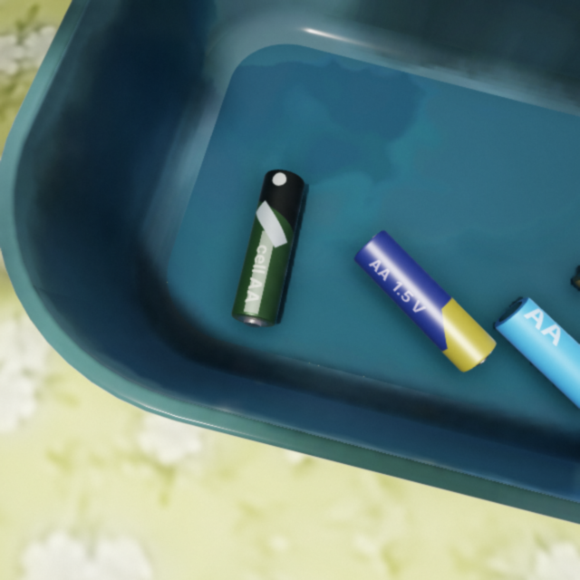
(1) Calculate the distance from the sky blue battery near x=542, y=334 to the green battery near x=265, y=279. Give it in mm. Leave out the unit.
Solution: 84
(2) Say which is nearer to the lens: the point at x=571, y=208 or the green battery near x=265, y=279.
Solution: green battery near x=265, y=279
(3) Which has the larger distance to the camera, the point at x=397, y=213 or the point at x=4, y=495?
Solution: point at x=397, y=213
(4) Estimate the camera's range to the sky blue battery near x=542, y=334. Give it in mm. Leave out the unit.
Solution: 143
(5) i need the depth for the point at x=112, y=80
Give it in mm. Leave out the unit.
Solution: 125
